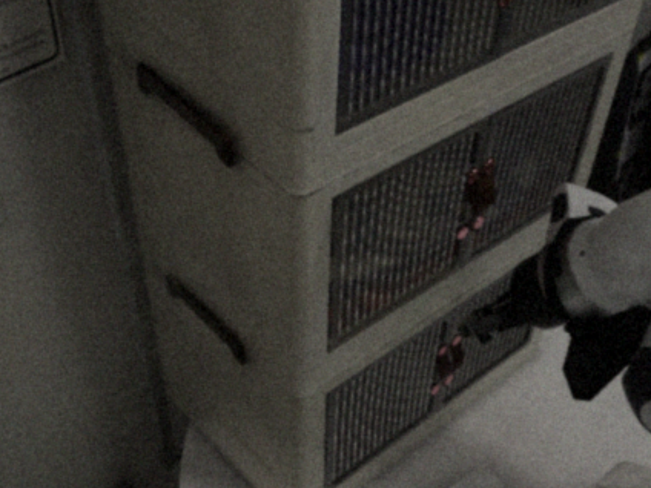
Q1. Please tell me the depth of the white cabinet at pixel (396,401) as seen from the camera.
A1. around 1076 mm

Q2. Please tell me the depth of the point at (89,191) as seen from the camera.
A2. around 993 mm

Q3. Please tell me the depth of the point at (244,353) as seen from the camera.
A3. around 944 mm

Q4. Please tell me the depth of the point at (23,327) as seen from the camera.
A4. around 1004 mm

